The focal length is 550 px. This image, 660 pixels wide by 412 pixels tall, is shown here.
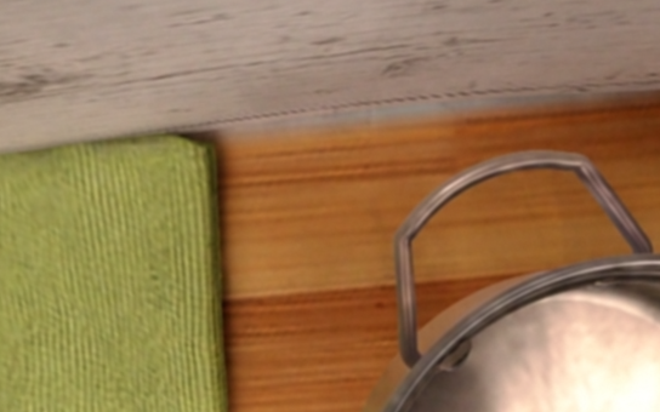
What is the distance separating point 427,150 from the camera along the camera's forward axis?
17.1 centimetres

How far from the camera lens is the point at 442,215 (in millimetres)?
171

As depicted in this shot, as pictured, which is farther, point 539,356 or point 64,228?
point 64,228

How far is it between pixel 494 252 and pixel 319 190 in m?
0.057

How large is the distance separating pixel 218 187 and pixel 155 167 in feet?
0.067

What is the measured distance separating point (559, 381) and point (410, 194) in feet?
0.249

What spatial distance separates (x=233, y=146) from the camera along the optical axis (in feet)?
0.557

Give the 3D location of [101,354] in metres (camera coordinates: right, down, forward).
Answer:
(-0.068, 0.044, 0.159)

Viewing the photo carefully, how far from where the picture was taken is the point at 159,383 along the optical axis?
158 millimetres

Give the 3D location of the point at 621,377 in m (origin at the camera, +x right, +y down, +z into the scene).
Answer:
(0.058, 0.034, 0.110)

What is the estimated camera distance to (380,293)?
0.559 ft

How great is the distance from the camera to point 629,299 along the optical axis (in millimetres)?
110

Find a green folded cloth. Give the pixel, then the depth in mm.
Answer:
[51,262], 159 mm

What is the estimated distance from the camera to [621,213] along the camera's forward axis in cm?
8.4

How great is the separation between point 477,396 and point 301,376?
0.246 ft

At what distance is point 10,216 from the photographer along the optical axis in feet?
0.521

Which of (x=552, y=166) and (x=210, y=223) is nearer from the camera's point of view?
(x=552, y=166)

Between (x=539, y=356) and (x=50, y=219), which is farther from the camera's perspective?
(x=50, y=219)
